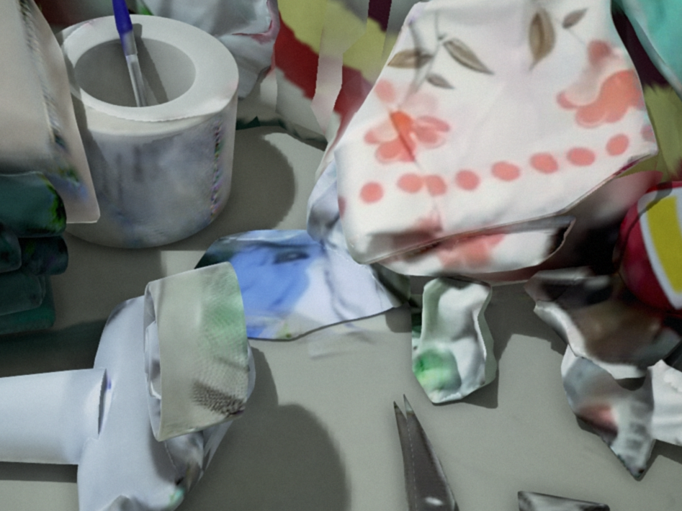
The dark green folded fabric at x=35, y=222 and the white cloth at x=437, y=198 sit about 228 mm from each other.
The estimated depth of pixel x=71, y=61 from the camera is 657 mm.
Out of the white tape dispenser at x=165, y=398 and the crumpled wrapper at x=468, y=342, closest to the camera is the white tape dispenser.
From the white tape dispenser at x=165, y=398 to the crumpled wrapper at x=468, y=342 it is 224 mm.
